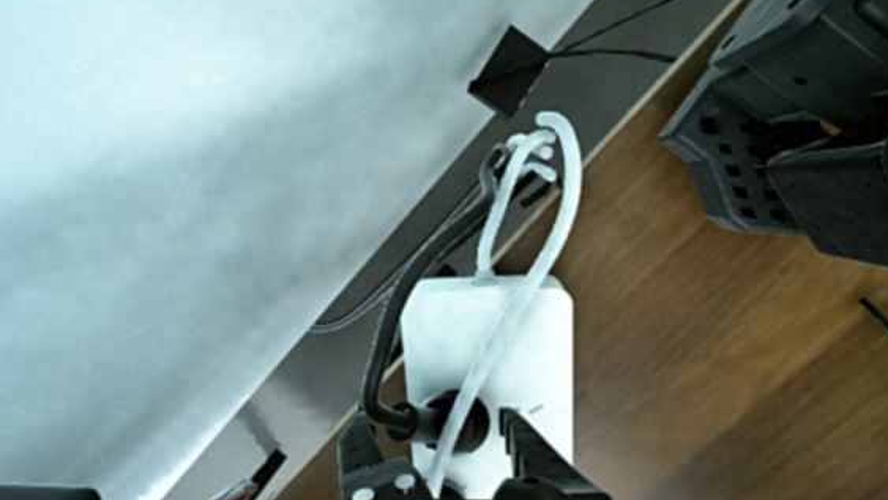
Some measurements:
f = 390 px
(1) How far apart sideways are the gripper tips and the surface at <835, 456>, and in what direction? Report lengths in millimetres. Positive means right.
Solution: 197
(2) how far do my fingers have to go to hit the surface at <612, 311>, each way
Report lengths in millimetres. Use signs: + is right and up and forward.
Solution: [74, 36, 30]
(3) How far in front of the end effector tip, along its axis, is the surface at <835, 456>? Report lengths in millimetres.
Solution: 29
(4) Check the wrist cam and decide if the hand goes up or down to aim at the surface at <835, 456>.
Solution: down
